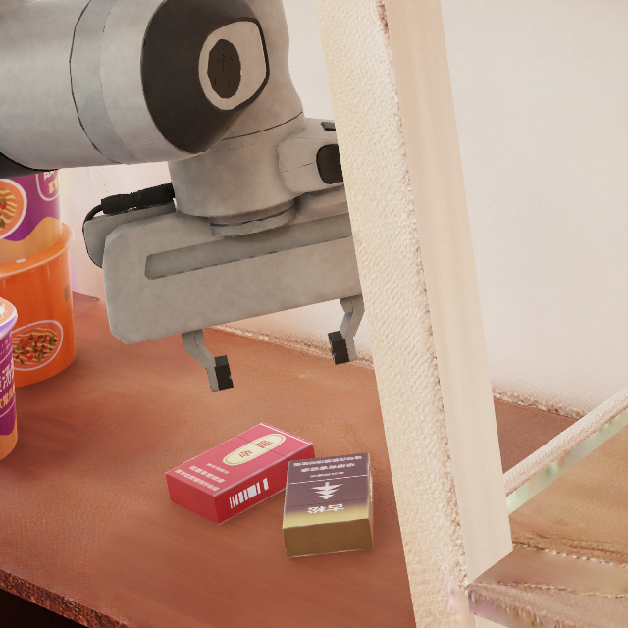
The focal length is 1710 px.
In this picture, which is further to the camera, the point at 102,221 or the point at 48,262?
the point at 48,262

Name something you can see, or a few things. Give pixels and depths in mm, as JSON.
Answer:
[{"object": "red cigarette pack", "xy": [257, 451], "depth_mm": 1177}]

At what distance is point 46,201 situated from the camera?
136.4 centimetres

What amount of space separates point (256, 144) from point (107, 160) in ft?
0.32

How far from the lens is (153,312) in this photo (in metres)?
1.05

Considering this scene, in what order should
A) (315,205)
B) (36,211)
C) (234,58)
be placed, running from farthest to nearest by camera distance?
(36,211) → (315,205) → (234,58)

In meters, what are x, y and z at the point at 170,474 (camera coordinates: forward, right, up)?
(1.165, -0.098, -0.110)

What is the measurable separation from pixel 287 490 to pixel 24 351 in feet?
1.14

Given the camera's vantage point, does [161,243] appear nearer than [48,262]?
Yes

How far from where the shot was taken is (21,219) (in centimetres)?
135.0

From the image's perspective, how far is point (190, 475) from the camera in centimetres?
115.9

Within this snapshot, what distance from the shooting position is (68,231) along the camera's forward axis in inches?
55.49

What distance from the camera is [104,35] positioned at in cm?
90.9

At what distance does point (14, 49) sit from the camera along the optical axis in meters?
0.93

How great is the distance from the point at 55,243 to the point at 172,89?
1.665ft

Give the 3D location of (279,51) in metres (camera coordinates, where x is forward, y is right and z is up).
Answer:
(1.004, -0.021, 0.155)

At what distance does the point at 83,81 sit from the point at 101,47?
0.02 m

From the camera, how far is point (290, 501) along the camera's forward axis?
1.11 meters
